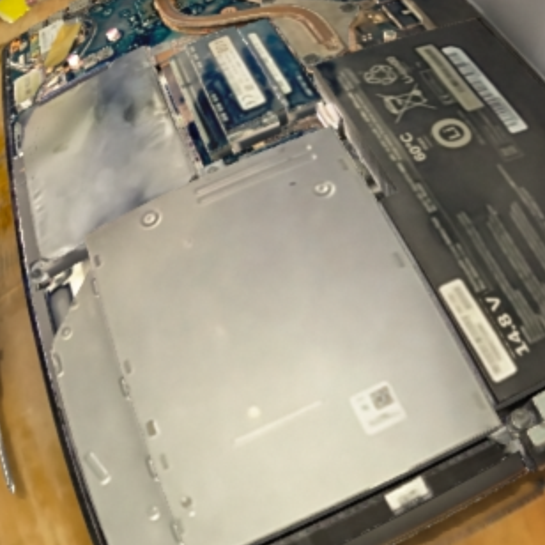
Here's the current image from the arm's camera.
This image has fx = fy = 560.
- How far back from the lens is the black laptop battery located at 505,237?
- 174 millimeters
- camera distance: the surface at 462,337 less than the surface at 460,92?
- yep
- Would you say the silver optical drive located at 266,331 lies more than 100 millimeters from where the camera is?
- yep
